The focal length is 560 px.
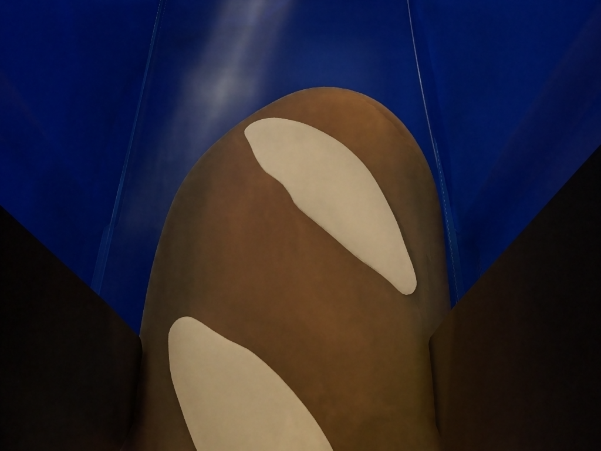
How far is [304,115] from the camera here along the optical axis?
122 millimetres

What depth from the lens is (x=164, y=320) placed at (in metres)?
0.099

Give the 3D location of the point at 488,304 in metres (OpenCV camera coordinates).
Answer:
(0.023, 0.010, 0.069)

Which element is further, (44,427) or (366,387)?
(366,387)

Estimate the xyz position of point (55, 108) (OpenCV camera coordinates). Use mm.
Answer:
(-56, -26, 128)

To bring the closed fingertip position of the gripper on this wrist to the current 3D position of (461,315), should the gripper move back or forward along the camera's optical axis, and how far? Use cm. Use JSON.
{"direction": "back", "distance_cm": 2.1}

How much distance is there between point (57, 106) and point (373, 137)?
0.072 meters

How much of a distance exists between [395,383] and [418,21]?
14.7 centimetres

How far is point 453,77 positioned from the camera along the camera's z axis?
16.0cm

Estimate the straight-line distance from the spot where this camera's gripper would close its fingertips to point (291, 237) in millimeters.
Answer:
23

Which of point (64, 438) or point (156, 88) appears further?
point (156, 88)

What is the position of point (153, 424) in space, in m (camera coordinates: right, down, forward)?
(-0.024, 0.032, 0.091)

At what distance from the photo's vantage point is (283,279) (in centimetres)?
9.8

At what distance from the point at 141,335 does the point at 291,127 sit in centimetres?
5.1

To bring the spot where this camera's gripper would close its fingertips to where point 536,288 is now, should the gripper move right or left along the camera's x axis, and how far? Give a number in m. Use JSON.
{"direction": "right", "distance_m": 0.027}

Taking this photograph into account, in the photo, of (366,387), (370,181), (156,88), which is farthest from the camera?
(156,88)

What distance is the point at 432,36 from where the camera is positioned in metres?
0.181

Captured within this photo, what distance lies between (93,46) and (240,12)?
0.238ft

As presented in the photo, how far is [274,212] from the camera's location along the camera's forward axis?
0.105 meters

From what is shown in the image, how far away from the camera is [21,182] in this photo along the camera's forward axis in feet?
0.408

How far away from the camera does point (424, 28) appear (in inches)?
7.47

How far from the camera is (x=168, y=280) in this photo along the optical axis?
4.08 inches

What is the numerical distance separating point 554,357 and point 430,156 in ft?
0.405

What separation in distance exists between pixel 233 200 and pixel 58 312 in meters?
0.047

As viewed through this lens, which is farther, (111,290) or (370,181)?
(111,290)

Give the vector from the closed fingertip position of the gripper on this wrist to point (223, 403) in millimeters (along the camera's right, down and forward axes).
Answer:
(-9, 3, -12)

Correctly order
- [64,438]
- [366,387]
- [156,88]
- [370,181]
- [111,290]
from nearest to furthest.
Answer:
1. [64,438]
2. [366,387]
3. [370,181]
4. [111,290]
5. [156,88]
